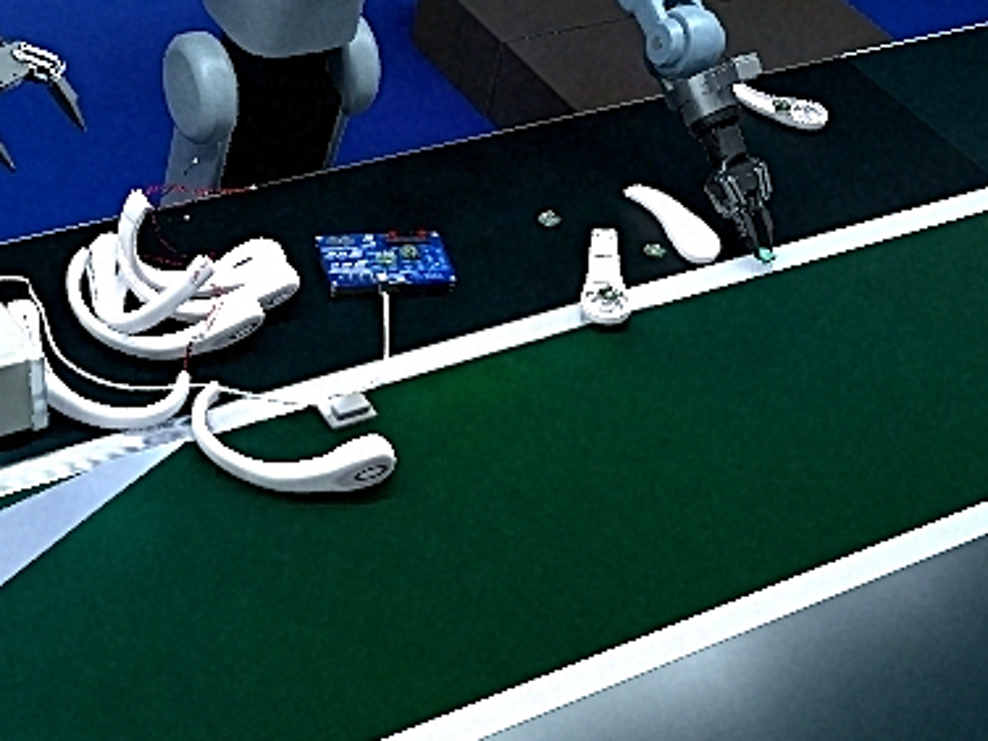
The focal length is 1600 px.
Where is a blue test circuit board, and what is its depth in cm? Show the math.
Pixel: (432, 271)
Edges: (320, 264), (449, 260)
Size in pixels = √((449 − 320)² + (264 − 260)²) = 129 px
Physical size ≈ 17.0 cm
Distance = focal length × physical size / size in pixels = 1600 × 17.0 / 129 = 210.9 cm
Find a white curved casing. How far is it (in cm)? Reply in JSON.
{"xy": [119, 416], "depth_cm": 179.9}
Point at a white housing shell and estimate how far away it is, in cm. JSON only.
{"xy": [605, 248], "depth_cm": 213.3}
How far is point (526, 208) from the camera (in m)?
2.20
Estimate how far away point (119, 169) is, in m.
3.40
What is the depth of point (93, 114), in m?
3.51
